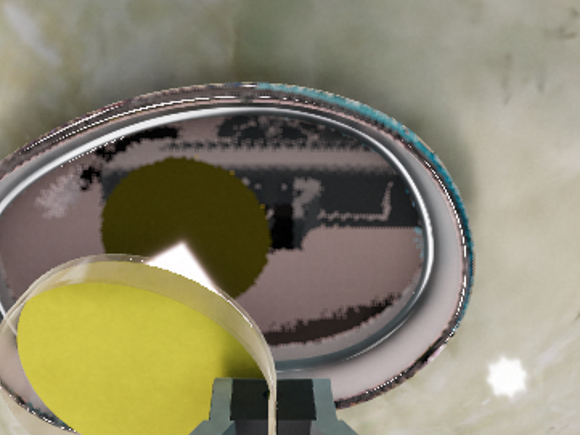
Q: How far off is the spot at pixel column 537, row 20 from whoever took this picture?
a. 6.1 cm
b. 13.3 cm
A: b. 13.3 cm
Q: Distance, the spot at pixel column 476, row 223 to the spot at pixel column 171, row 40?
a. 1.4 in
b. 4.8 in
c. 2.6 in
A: b. 4.8 in
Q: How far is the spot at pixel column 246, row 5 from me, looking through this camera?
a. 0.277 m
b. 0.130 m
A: b. 0.130 m
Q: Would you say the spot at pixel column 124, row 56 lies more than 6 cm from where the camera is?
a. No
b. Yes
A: b. Yes
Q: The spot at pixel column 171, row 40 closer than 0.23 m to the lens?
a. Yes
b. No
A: a. Yes
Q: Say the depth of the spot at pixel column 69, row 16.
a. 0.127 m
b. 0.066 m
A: a. 0.127 m
